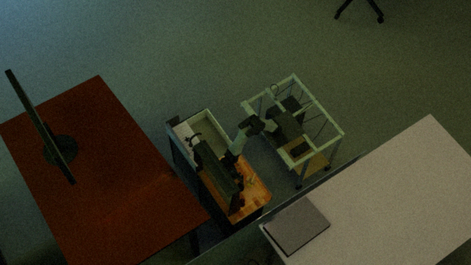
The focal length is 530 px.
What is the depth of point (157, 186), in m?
2.98
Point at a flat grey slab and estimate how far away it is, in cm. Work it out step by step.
Position in the image: (303, 220)
Opposite edges: (274, 242), (318, 210)
Span in the image = √((318 - 274)² + (242 - 210)²) = 54 px
True span ≈ 30.6 cm
Depth = focal length × true span / span in the image = 530 × 30.6 / 54 = 300.3 cm
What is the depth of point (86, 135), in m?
3.11
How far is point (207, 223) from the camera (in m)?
3.62
